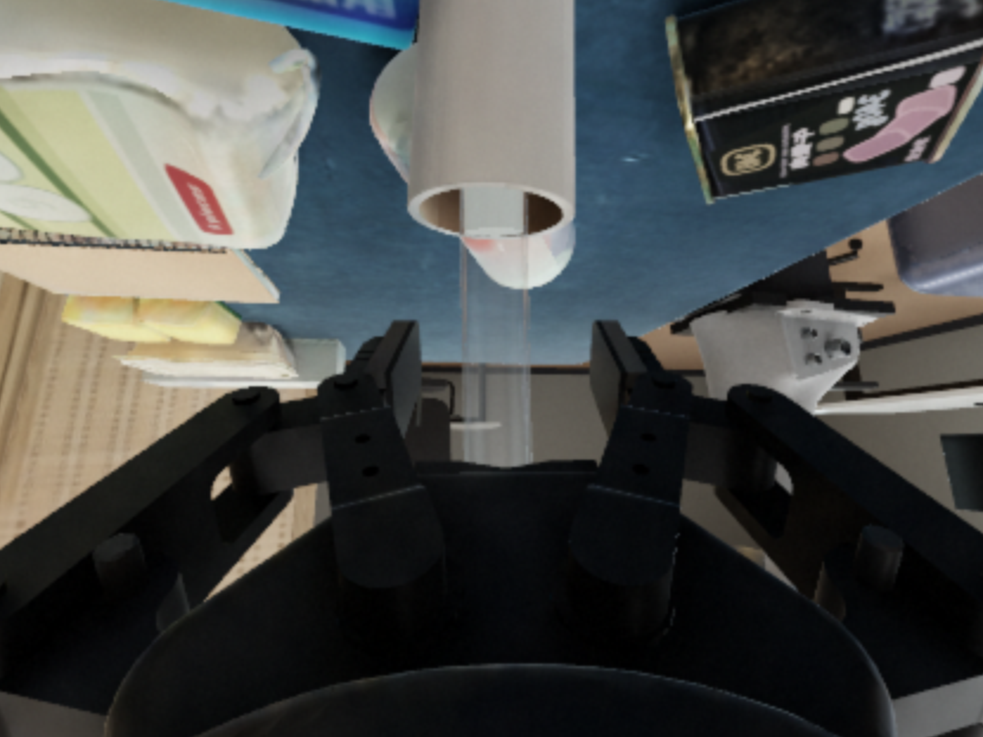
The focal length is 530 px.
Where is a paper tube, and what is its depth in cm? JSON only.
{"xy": [510, 105], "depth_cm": 13.8}
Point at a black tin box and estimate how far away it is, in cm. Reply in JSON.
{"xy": [889, 72], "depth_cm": 17.1}
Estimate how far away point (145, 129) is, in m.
0.172
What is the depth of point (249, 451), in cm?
10.5
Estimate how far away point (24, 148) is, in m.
0.170
